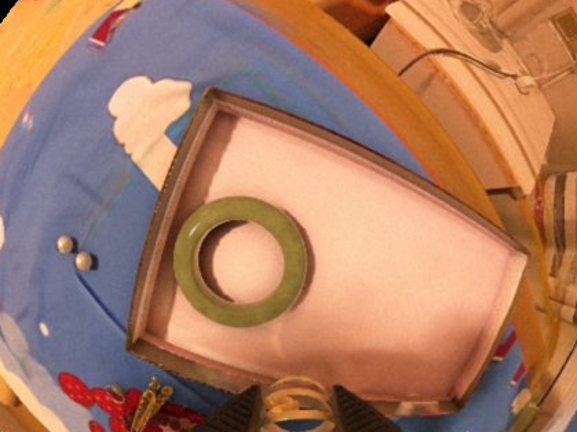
viewer distance to the surface at [333, 307] - 6.4 inches
camera depth of the green jade bangle at [263, 213] - 5.6 inches
depth to the surface at [378, 330] - 6.5 inches
